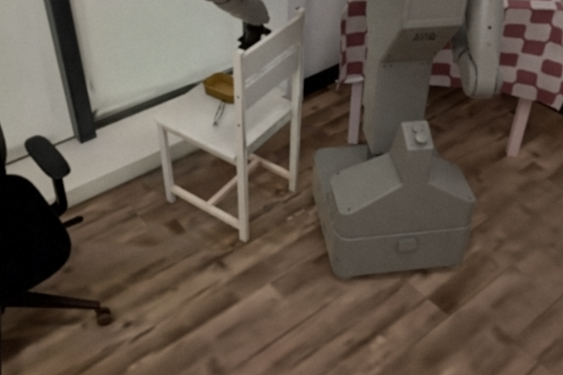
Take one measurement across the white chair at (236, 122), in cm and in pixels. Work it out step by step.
Real size ≈ 56.4 cm
Endpoints: (154, 119), (300, 125)
Apparent size = √((300 - 154)² + (125 - 119)²) = 146 px
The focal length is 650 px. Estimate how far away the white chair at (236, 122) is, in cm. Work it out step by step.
Distance = focal length · real size / apparent size = 650 · 56.4 / 146 = 251.1 cm
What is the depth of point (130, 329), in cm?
221.1
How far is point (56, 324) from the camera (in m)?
2.223
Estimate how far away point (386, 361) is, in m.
2.118
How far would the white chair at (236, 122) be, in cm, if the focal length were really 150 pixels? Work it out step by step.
Distance = focal length · real size / apparent size = 150 · 56.4 / 146 = 57.9 cm
